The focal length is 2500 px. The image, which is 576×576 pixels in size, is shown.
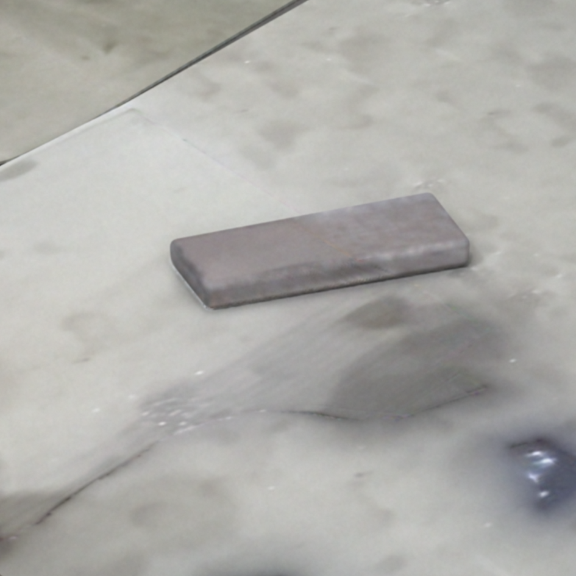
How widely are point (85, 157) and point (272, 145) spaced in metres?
0.121

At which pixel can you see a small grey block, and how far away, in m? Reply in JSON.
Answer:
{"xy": [308, 250], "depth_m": 1.455}

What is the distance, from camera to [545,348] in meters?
1.391

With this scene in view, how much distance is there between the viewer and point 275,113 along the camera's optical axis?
165.5 centimetres

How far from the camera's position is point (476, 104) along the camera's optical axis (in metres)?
1.660

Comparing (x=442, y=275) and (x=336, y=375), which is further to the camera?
(x=442, y=275)

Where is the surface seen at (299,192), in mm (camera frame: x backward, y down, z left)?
(-1557, -59, -7)

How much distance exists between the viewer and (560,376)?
53.73 inches

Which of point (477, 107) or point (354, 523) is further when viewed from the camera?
point (477, 107)

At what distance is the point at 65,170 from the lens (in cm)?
159.1

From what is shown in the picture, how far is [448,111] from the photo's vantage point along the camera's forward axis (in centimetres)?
165.2

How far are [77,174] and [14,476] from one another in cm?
33.9

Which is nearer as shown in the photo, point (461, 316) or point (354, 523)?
point (354, 523)

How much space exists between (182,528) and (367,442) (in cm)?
12.0

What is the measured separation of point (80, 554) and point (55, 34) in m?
0.645

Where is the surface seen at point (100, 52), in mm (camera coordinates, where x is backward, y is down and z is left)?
(-1765, -166, 132)

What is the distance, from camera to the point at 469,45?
1.742m

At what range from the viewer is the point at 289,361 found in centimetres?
138.5
